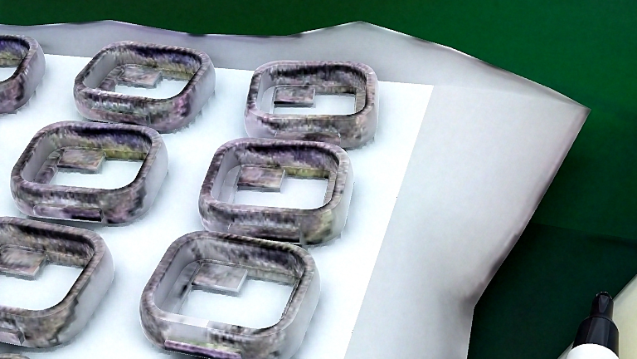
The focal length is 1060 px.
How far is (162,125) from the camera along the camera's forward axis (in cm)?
39.7

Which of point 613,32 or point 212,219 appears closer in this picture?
point 212,219

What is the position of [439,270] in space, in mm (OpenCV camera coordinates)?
(40, 30, 353)

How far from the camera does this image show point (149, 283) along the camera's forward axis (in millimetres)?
316

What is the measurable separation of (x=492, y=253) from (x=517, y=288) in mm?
20

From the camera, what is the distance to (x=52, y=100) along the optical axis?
0.420 m

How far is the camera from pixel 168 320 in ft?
0.996

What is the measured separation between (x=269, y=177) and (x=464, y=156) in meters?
0.073

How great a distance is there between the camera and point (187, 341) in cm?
30.3

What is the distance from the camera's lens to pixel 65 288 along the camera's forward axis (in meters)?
0.334

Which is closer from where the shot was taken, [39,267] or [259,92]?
[39,267]

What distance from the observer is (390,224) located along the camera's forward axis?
0.354 meters

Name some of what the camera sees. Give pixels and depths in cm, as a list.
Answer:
- marker pen [598,342]: 33.5 cm

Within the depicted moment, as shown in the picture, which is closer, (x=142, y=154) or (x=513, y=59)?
(x=142, y=154)

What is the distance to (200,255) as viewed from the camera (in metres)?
0.336

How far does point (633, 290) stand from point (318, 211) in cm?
12.0

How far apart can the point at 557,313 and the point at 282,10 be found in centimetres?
24.8

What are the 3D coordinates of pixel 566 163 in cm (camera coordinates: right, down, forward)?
(10.3, -0.7, 44.1)
